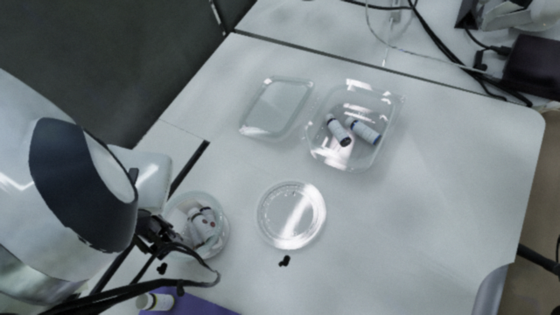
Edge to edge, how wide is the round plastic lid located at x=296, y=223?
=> 13.2cm
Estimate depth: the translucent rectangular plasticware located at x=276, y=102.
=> 63.2cm
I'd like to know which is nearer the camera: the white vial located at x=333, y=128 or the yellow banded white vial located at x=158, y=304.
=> the yellow banded white vial
